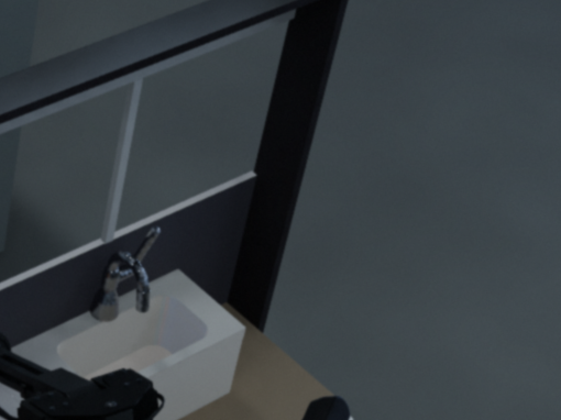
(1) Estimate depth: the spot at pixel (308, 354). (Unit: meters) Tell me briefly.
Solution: 3.03 m.
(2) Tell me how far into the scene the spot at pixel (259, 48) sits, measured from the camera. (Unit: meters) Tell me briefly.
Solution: Looks like 3.61 m.
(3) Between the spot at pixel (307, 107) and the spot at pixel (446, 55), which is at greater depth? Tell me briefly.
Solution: The spot at pixel (446, 55) is the more distant one.
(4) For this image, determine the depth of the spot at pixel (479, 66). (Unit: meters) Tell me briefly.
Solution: Somewhere near 3.70 m.
